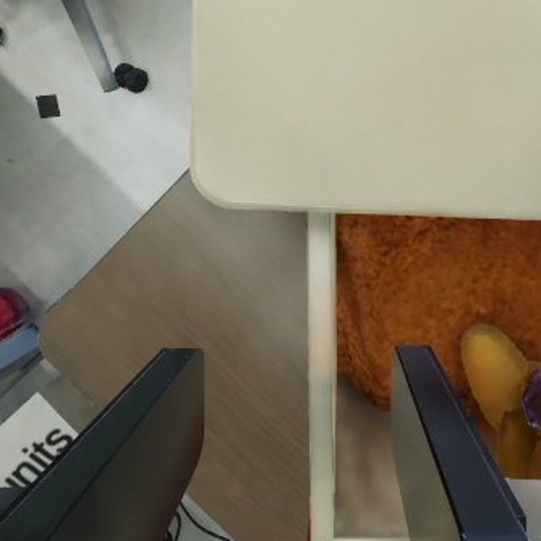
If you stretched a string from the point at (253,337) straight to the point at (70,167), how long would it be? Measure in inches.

37.4

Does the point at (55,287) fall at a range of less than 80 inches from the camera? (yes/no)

Yes.

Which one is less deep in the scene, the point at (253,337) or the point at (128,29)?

point at (253,337)

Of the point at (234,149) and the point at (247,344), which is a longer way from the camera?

point at (247,344)

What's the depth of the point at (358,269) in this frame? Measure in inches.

4.6

